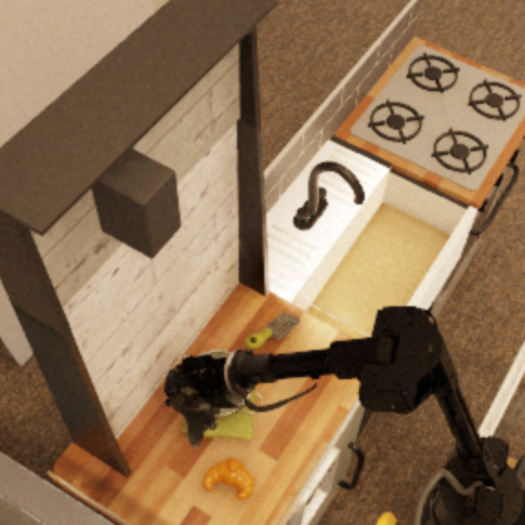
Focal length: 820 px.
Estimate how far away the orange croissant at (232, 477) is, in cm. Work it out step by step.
Actual size ~ 6.2 cm
Edge pixels: (208, 471), (255, 483)
Apparent size = sqrt((255 - 208)**2 + (483 - 471)**2) = 49 px
Depth = focal length * actual size / apparent size = 820 * 6.2 / 49 = 103.8 cm
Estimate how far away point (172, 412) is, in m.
1.120
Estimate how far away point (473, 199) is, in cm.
136.4
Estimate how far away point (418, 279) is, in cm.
138.2
